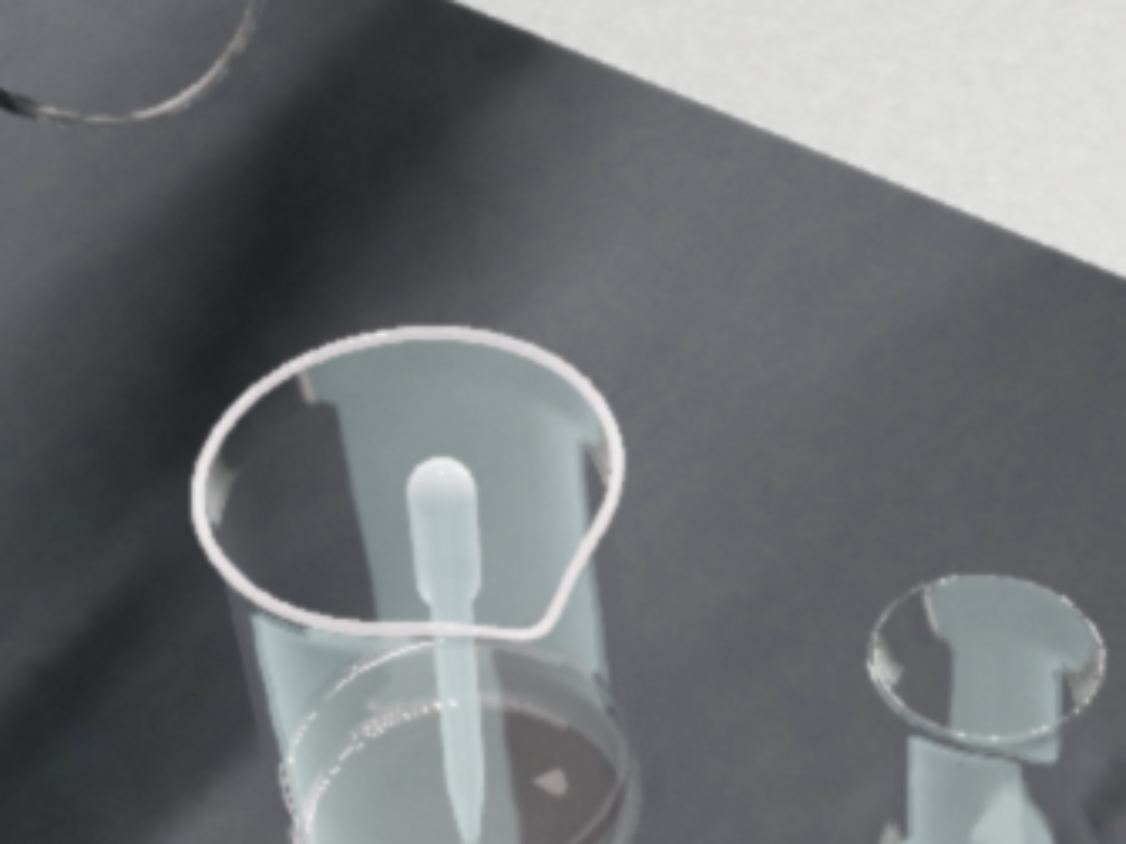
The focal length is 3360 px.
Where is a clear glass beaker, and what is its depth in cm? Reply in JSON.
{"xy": [411, 818], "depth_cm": 74.7}
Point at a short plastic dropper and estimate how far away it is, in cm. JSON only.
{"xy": [455, 549], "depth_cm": 67.6}
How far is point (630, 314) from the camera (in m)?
0.942
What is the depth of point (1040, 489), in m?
0.879
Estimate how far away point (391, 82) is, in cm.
102.8
